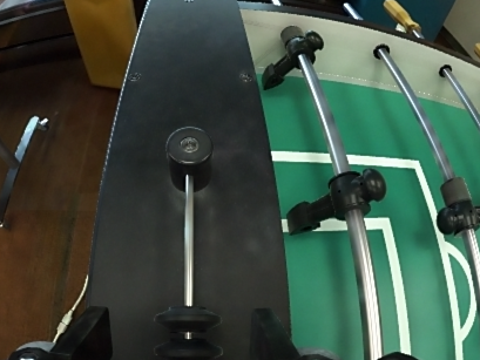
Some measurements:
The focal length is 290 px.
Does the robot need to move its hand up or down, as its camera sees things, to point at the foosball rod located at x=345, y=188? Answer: Up
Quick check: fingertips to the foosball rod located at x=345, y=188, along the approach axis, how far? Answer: About 0.116 meters
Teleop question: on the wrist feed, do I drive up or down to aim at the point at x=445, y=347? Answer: Down
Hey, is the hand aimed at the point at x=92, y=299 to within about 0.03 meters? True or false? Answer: False
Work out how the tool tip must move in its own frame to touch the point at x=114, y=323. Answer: Left: 0.039 meters / down: 0.021 meters / forward: 0.043 meters
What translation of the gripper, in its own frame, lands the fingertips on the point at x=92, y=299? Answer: Left: 0.053 meters / down: 0.011 meters / forward: 0.049 meters
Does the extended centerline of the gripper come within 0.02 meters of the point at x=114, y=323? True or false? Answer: False
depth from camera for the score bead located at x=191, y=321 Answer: About 0.117 meters
